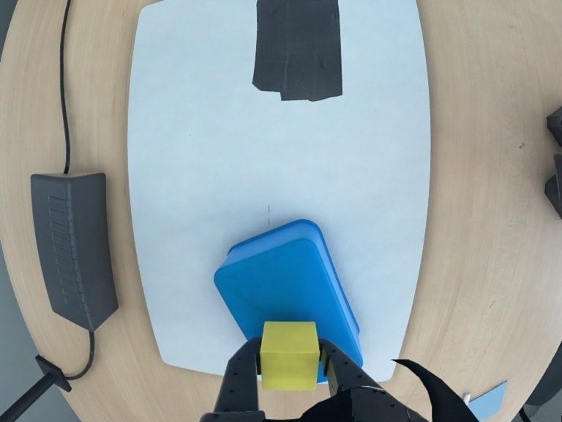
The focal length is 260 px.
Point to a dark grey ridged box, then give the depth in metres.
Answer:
(77, 286), 0.142 metres

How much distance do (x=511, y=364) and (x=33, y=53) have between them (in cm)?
63.6

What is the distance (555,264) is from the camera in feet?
0.471

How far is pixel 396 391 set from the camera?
0.596 feet

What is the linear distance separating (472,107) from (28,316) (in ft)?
1.850

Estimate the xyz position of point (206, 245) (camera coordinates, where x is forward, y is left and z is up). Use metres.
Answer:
(0.164, 0.049, -0.022)

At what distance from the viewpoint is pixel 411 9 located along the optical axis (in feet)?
0.394

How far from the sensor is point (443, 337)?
0.167 metres

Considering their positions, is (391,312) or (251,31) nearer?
(251,31)

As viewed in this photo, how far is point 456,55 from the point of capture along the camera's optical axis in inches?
5.04

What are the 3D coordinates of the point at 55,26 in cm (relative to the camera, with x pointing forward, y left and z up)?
(14.9, 24.0, 19.7)

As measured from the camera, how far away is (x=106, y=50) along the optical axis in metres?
0.151

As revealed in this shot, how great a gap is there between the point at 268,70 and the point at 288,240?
0.100 m

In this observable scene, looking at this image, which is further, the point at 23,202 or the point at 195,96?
the point at 23,202

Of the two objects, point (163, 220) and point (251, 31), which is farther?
point (163, 220)

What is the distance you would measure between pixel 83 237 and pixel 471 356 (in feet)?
1.114

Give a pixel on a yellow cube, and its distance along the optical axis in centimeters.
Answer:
(282, 363), 9.6 centimeters

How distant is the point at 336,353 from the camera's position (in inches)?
3.87

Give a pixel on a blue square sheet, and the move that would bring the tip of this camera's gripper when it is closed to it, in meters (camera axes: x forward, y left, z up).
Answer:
(482, 410), offset (0.062, -0.246, -0.179)

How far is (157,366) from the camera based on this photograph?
203 mm
